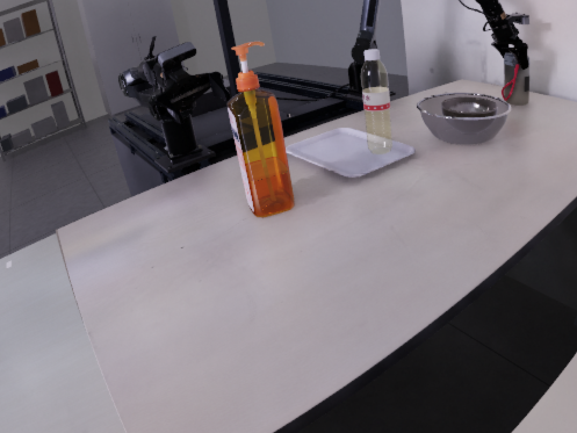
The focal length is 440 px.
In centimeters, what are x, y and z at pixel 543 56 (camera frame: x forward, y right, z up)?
(114.0, 79.7, 50.6)

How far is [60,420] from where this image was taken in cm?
41.7

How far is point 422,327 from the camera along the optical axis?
46.5 centimetres

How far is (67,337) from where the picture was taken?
1.800 ft

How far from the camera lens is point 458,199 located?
70.4 centimetres

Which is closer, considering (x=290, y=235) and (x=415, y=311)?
(x=415, y=311)

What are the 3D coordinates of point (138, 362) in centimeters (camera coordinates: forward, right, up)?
(48.1, -18.0, -17.4)

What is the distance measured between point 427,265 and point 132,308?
41.1 cm

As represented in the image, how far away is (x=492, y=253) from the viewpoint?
559mm

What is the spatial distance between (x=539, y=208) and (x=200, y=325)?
1.826 ft

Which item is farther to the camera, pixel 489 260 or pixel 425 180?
pixel 425 180

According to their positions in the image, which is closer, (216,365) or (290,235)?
(216,365)

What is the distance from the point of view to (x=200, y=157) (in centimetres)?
99.6

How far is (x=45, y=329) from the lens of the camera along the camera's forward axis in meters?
0.570

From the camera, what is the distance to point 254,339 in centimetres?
49.3

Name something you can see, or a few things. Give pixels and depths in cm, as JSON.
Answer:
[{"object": "orange soap bottle", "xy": [264, 145], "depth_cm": 68.6}, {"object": "flask", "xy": [519, 96], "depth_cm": 110.2}, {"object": "water bottle", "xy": [372, 96], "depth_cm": 84.5}, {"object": "large grey bowl", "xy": [482, 132], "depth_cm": 84.5}, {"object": "white tray", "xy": [355, 161], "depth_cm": 89.3}]

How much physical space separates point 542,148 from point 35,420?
3.404 ft

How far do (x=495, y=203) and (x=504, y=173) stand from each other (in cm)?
12.7
